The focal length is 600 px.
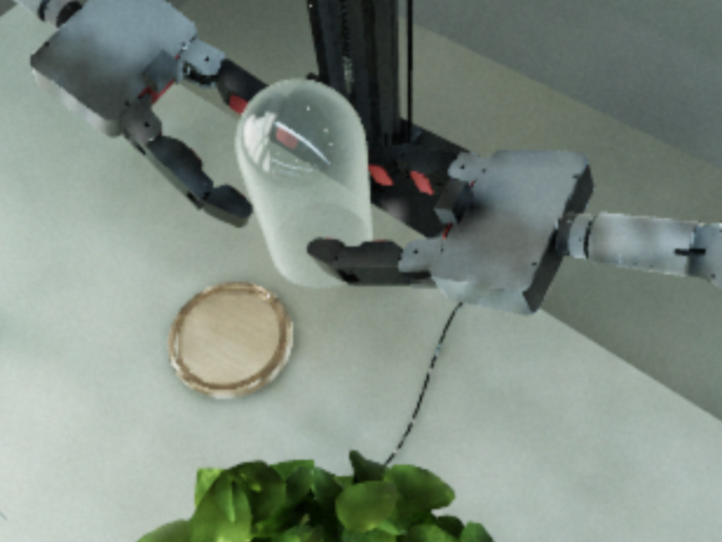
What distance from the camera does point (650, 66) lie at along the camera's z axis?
1748 millimetres

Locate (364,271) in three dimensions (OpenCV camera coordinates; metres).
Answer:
(0.010, 0.010, 0.693)

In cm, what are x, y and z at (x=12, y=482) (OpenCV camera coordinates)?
(-44.0, 28.1, 77.1)

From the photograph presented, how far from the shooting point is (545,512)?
0.696 m

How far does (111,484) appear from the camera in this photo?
0.759m

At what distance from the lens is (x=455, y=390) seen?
0.784 meters

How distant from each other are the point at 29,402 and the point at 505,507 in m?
0.645

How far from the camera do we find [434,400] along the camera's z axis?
2.559 feet

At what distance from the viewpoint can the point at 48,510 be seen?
2.457 feet

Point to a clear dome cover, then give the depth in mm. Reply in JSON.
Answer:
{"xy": [301, 188], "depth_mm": 679}

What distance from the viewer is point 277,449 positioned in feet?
2.506

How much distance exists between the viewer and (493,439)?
0.747 metres
